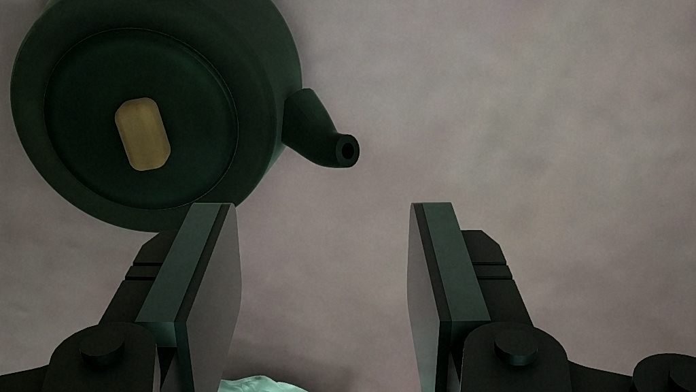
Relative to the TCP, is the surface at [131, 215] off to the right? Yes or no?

no

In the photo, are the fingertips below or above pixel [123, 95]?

below

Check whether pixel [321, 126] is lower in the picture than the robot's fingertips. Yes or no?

no

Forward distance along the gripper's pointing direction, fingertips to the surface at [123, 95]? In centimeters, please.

9.7 centimetres

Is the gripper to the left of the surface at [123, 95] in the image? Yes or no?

no

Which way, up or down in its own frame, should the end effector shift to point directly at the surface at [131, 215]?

down

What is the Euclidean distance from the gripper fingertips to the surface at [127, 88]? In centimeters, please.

11.5 centimetres

